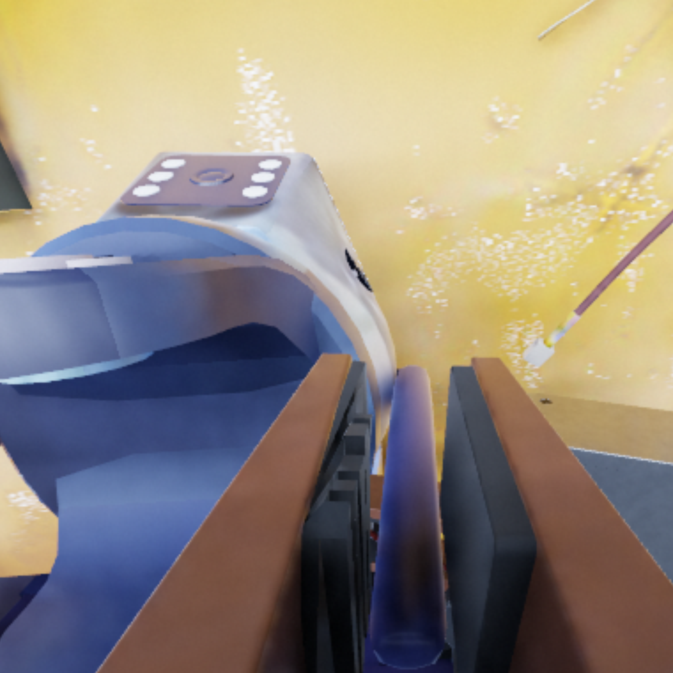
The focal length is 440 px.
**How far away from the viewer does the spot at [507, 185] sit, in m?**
0.210 meters

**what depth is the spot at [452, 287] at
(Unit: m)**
0.226 meters

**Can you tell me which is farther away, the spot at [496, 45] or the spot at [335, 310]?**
the spot at [496, 45]

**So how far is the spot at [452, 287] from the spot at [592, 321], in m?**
0.077 meters

